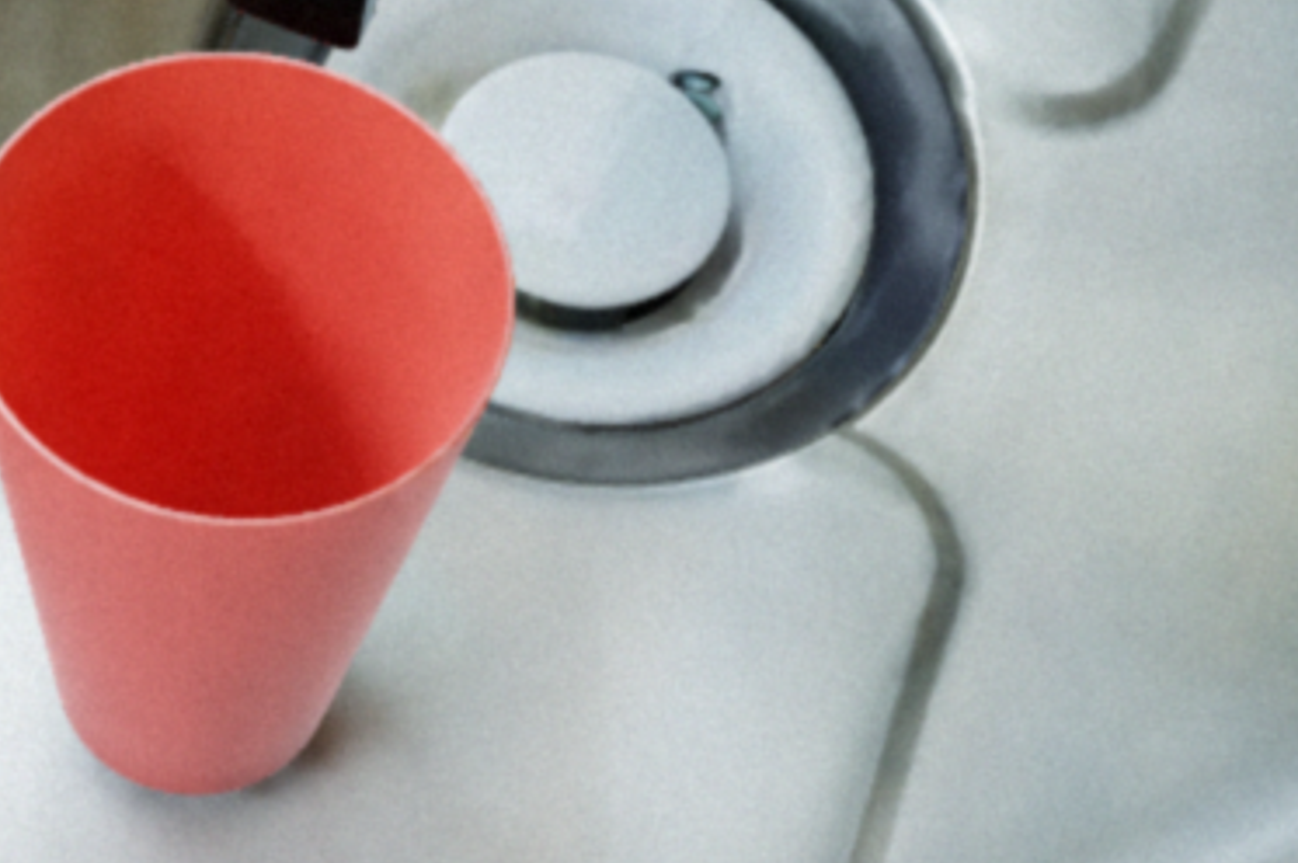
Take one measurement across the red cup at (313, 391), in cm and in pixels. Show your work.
Actual size ≈ 8.5 cm
Edges: (0, 476), (510, 339)
Apparent size = sqrt((510 - 0)^2 + (476 - 339)^2) = 528 px
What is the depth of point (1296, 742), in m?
0.542
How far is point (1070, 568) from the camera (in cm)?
56.3
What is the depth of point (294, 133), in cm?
43.3
